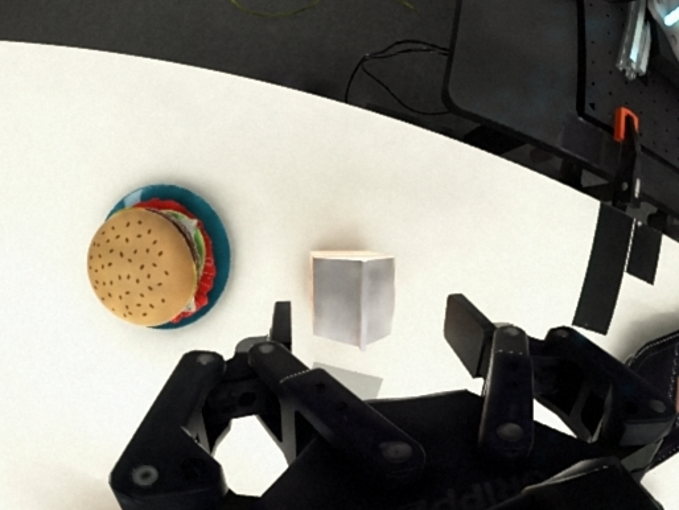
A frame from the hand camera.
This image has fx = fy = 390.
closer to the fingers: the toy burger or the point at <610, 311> the toy burger
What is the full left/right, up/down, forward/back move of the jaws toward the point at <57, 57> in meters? left: 0.233 metres, up: 0.154 metres, forward: 0.137 metres
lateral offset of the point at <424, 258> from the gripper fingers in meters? right: 0.057 metres
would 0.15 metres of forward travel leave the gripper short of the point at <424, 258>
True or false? false
